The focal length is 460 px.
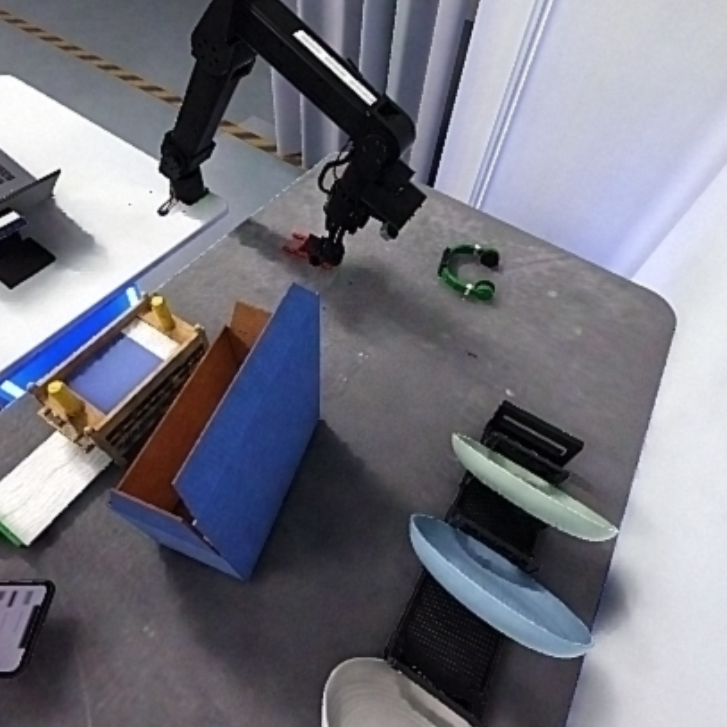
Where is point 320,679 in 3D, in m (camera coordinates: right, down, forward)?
(-0.046, 0.326, 0.529)

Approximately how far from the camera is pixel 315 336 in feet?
1.55

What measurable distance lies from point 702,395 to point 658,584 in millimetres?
253

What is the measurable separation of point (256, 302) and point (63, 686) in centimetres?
51.3

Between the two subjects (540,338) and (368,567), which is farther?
(540,338)

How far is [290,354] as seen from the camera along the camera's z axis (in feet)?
1.33

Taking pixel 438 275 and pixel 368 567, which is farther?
pixel 438 275

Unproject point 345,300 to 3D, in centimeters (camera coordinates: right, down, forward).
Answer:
(-3.2, -11.4, 78.2)

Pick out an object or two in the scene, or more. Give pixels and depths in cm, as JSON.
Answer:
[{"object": "headphones", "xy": [486, 290], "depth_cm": 78.0}, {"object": "green plate", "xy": [552, 502], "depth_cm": 45.6}, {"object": "blue plate", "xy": [479, 592], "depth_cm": 41.1}, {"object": "bunk bed", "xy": [115, 356], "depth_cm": 59.8}, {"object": "box", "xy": [233, 481], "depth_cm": 37.1}]

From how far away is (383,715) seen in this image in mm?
481

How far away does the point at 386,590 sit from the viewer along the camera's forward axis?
57.4cm

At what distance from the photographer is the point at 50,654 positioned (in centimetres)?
52.0

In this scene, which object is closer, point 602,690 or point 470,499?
point 602,690

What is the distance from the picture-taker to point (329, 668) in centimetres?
53.4

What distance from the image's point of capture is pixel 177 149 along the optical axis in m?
0.75

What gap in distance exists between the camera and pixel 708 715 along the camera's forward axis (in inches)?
14.22

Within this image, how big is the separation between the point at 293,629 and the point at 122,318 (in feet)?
1.41

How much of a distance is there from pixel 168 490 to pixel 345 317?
0.36 metres
